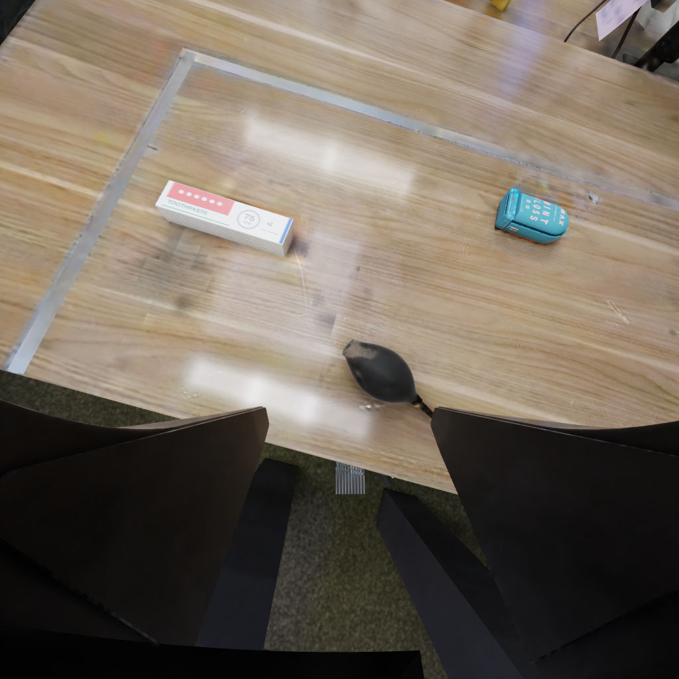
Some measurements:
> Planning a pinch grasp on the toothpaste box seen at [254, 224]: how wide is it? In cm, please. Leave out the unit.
4.5
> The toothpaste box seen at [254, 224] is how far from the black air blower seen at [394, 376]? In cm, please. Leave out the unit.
22.6
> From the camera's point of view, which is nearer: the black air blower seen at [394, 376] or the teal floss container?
black air blower
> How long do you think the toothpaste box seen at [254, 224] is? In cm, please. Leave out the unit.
15.2
